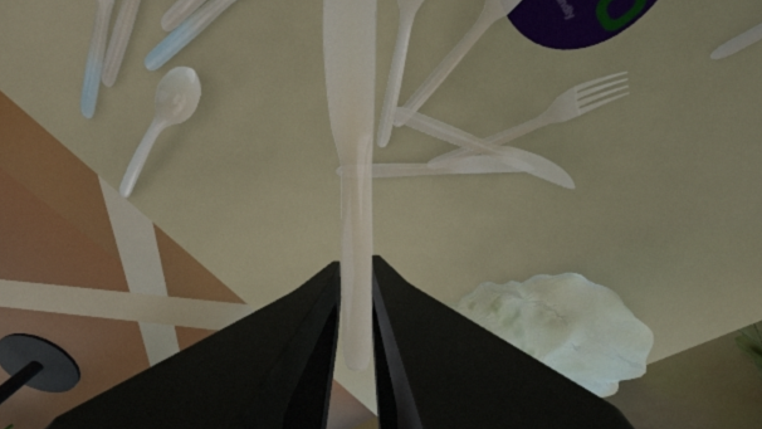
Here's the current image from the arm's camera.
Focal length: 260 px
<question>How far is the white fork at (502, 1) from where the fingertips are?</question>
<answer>Approximately 20.5 centimeters</answer>
